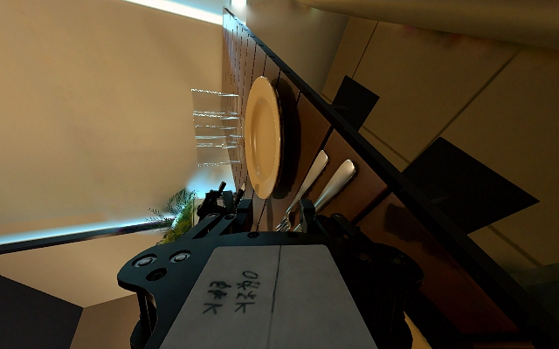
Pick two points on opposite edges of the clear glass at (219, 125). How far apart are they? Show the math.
Actual span: about 7.0 cm
Opposite edges: (219, 115), (219, 138)
Span in the image = 138 - 115 = 23 px
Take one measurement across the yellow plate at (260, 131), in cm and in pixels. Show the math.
Actual span: about 21.7 cm
Opposite edges: (262, 76), (262, 198)
Span in the image = 198 - 76 = 122 px
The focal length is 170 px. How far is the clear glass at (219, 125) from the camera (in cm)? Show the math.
Depth = focal length * actual span / span in the image = 170 * 7.0 / 23 = 51.7 cm
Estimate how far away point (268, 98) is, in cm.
27.8
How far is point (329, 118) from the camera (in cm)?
19.8
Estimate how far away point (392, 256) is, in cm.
5.7
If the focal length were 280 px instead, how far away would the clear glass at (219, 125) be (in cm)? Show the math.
Depth = focal length * actual span / span in the image = 280 * 7.0 / 23 = 85.2 cm
